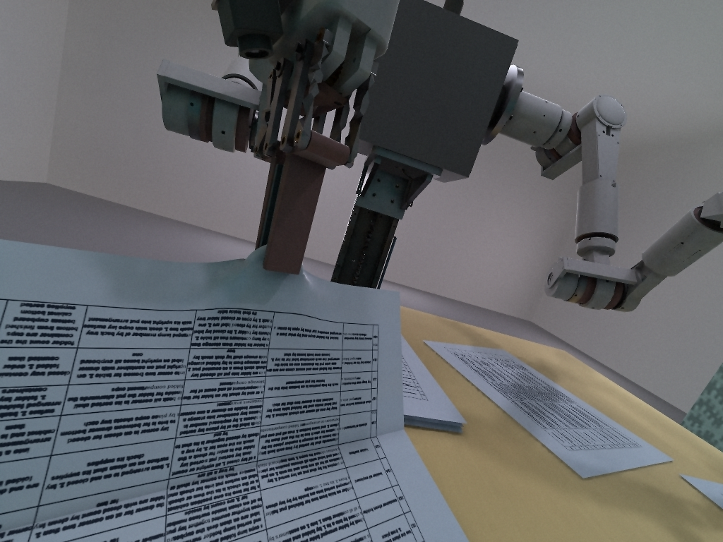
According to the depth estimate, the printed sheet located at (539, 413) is 16 inches from the camera.
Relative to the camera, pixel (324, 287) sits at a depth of 9 inches.
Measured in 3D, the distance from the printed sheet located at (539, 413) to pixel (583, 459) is 3 inches.
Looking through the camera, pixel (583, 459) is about 13 inches away.
